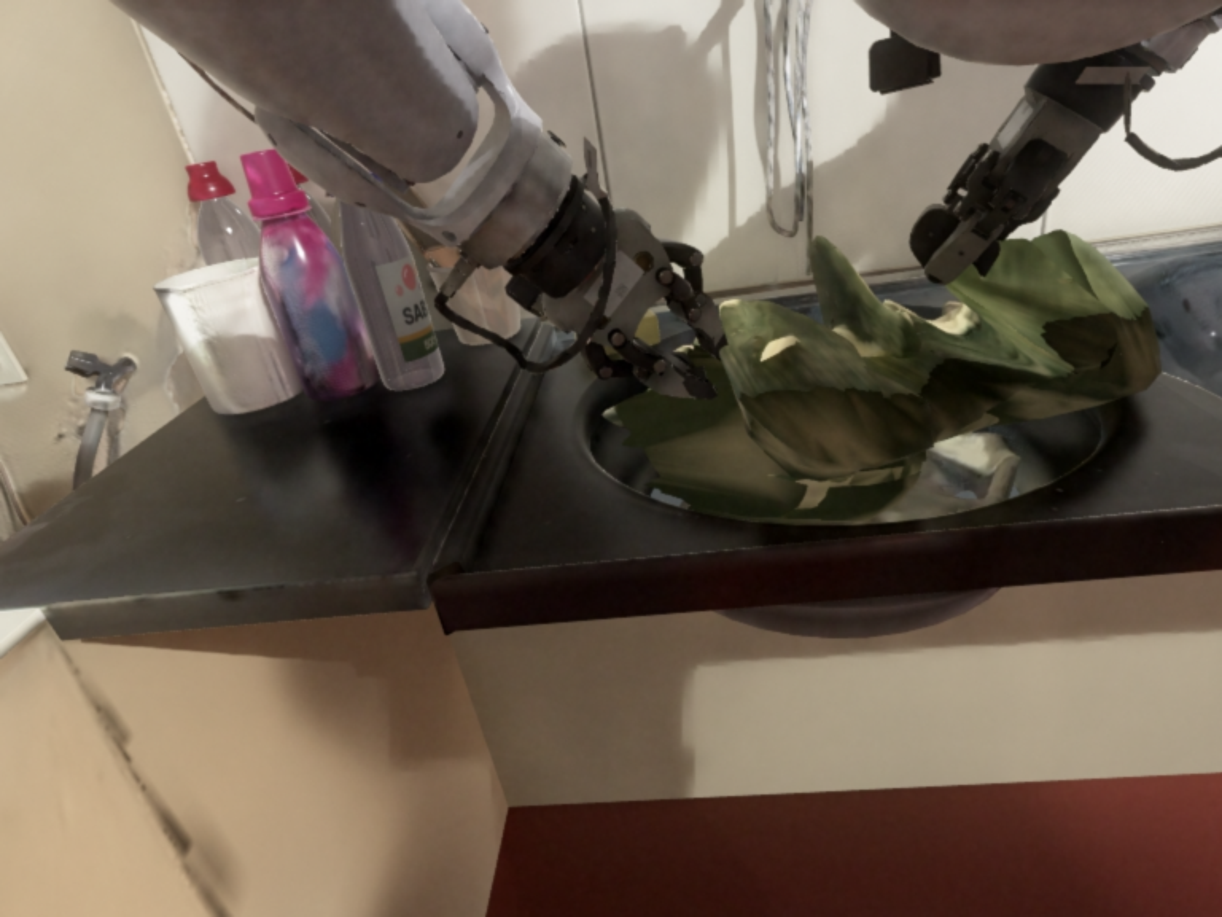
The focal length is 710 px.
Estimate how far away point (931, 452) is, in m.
0.711
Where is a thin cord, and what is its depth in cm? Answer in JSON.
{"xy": [772, 117], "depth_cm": 71.4}
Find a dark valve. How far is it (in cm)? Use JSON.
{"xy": [85, 362], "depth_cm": 90.2}
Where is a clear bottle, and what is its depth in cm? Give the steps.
Position in the image: (390, 336)
Opposite edges: (356, 301), (419, 281)
Size in the image = sqrt((419 - 356)**2 + (301 - 281)**2) = 66 px
Physical size ~ 6.4 cm
Depth = focal length * physical size / size in the image = 710 * 6.4 / 66 = 68.8 cm
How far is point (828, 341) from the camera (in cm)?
44.5
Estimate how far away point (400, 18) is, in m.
0.266
